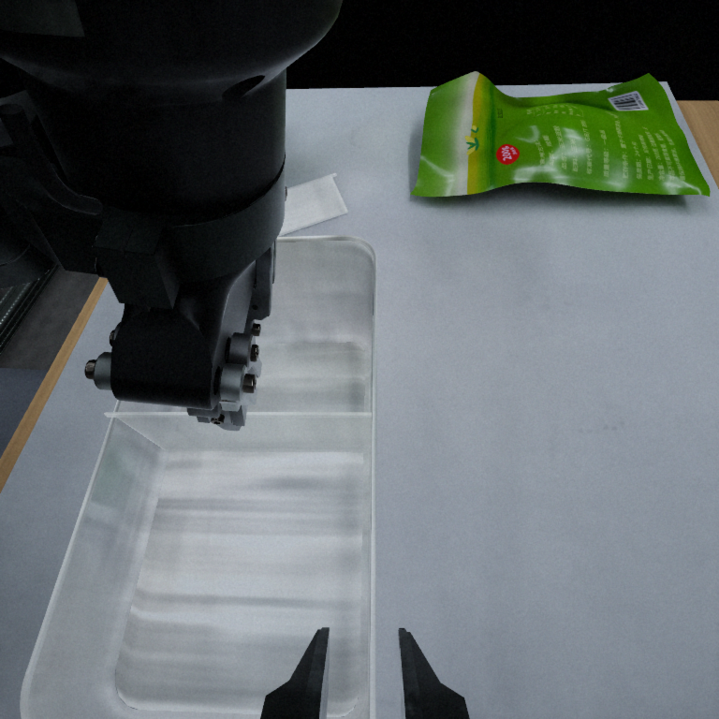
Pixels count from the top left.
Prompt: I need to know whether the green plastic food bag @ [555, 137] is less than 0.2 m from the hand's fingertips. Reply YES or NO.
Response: NO.

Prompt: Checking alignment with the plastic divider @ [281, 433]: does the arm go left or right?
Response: left

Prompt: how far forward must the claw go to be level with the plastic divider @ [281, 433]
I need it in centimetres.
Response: 10.8

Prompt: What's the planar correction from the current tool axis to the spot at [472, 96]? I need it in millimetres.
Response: 103 to the right and 312 up

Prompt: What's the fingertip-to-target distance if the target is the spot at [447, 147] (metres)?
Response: 0.372

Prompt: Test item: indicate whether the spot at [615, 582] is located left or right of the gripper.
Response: right

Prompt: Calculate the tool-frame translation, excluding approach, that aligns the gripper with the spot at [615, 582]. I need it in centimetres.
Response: 13.0 to the right and 3.1 down

